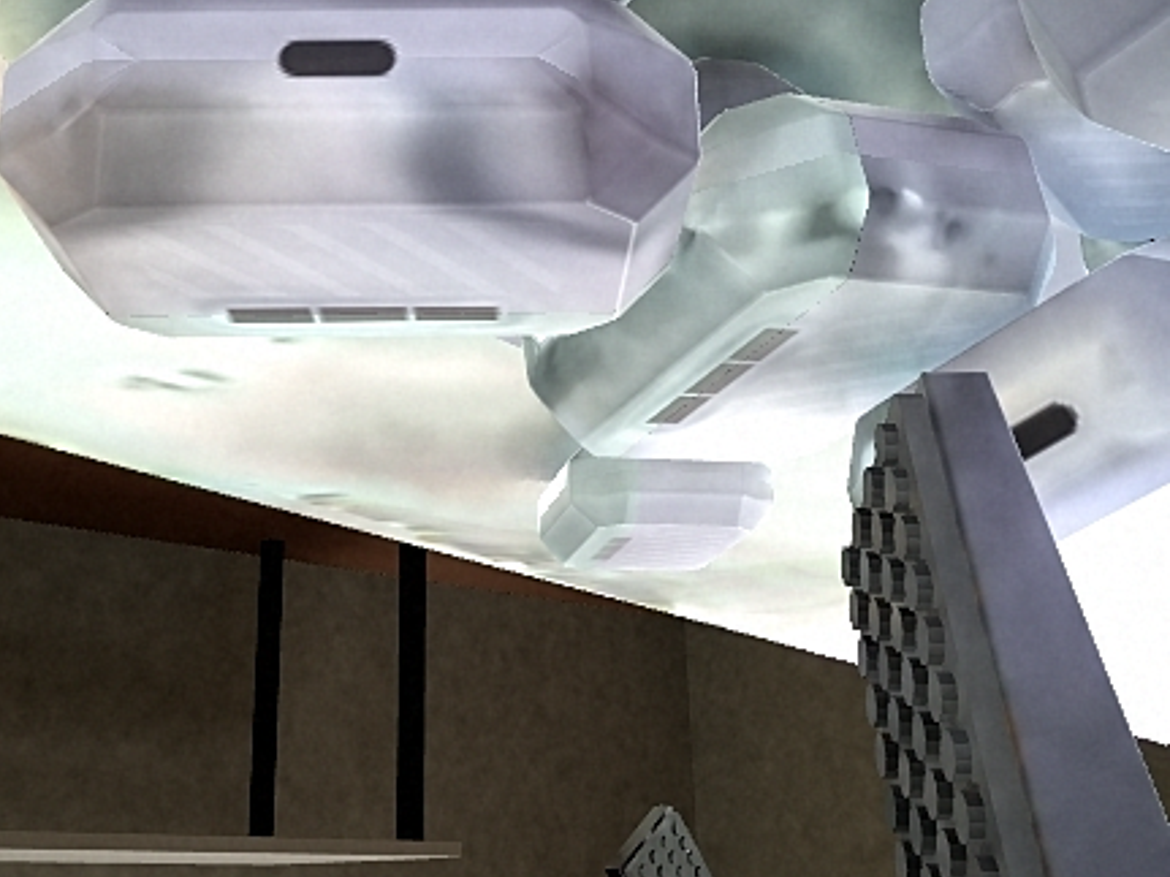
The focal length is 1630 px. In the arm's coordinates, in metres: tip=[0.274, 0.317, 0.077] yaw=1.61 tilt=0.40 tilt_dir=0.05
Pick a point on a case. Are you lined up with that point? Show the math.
Case: at (245, 199)
Spot straight below the gripper: (382, 244)
Error right in the picture ≈ -0.011 m
Error up in the picture ≈ 0.008 m
Picture right, in the arm's axes = (cos(yaw), sin(yaw)) = (cos(1.61), sin(1.61)) = (-0.039, 0.999)
Picture up, in the arm's axes = (-sin(yaw), cos(yaw)) = (-0.999, -0.039)
Move = error right × picture right + error up × picture up = -0.011 × (-0.039, 0.999) + 0.008 × (-0.999, -0.039) = (-0.008, -0.011) m
Goal = tip + move = (0.274, 0.317) + (-0.008, -0.011) = (0.266, 0.306) m
Length of the move = √((-0.008)² + (-0.011)²) = 0.014 m
Lined up (within 0.02 m)? 0.014 < 0.02, so yes
